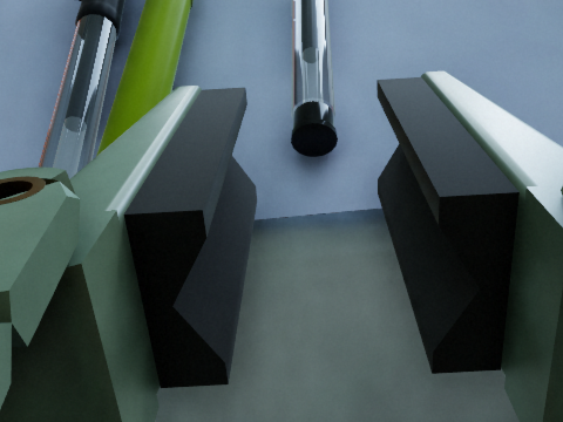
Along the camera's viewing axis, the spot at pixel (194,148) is 73mm out.
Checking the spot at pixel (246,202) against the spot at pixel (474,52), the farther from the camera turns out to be the spot at pixel (474,52).
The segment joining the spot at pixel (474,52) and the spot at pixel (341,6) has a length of 40mm.
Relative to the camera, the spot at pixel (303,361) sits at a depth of 98mm.
